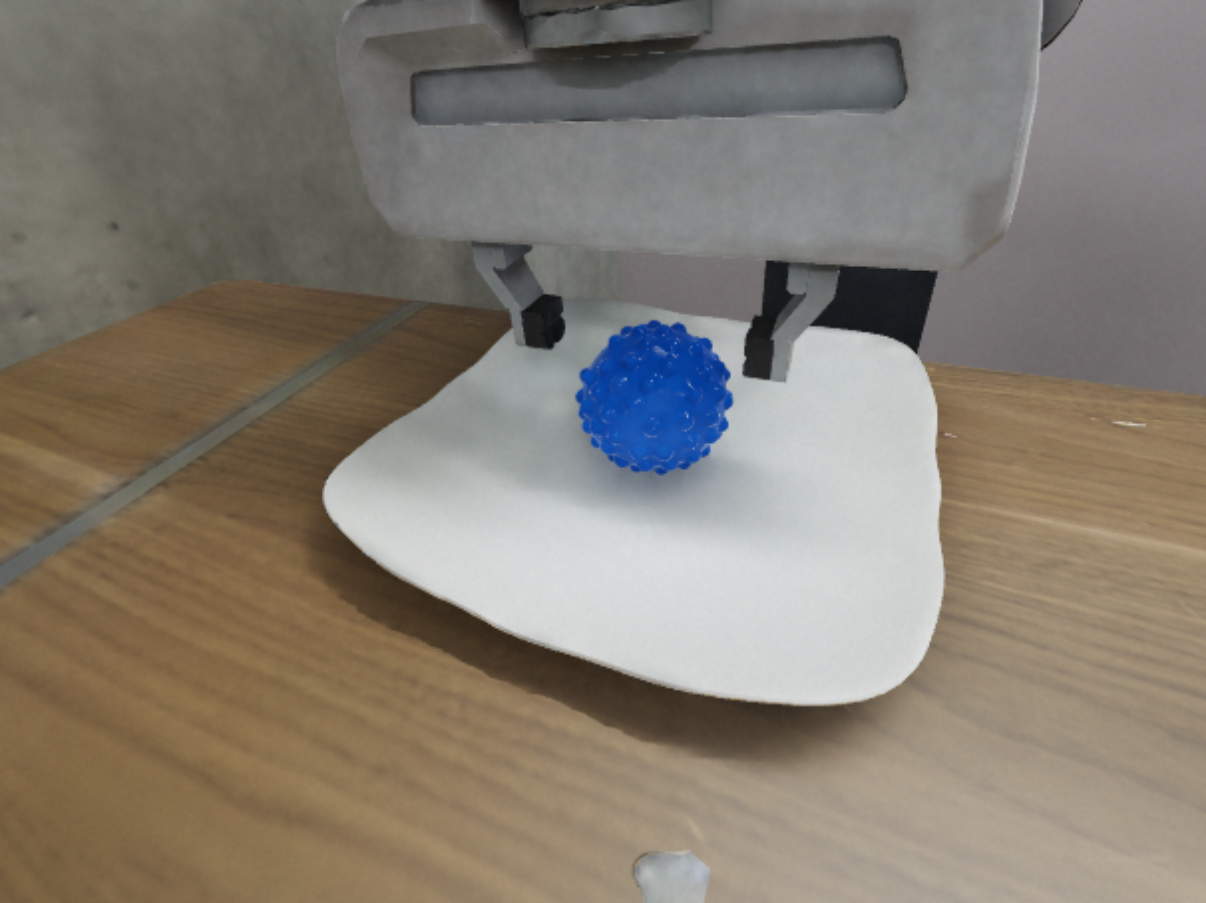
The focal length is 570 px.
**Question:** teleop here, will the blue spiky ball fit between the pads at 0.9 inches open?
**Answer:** No

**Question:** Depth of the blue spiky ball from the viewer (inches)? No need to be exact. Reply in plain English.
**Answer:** Approximately 8 inches.

